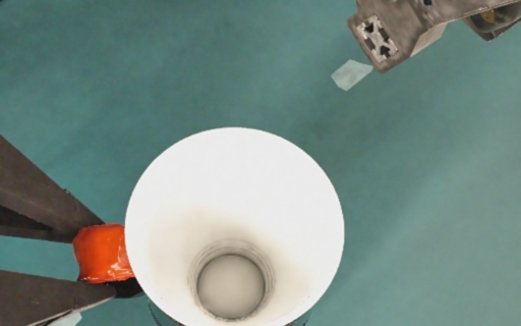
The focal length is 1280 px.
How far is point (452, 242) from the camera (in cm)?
61.1
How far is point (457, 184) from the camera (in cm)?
62.3
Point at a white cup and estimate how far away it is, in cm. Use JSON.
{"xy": [239, 264], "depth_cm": 54.6}
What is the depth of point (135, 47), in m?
0.656
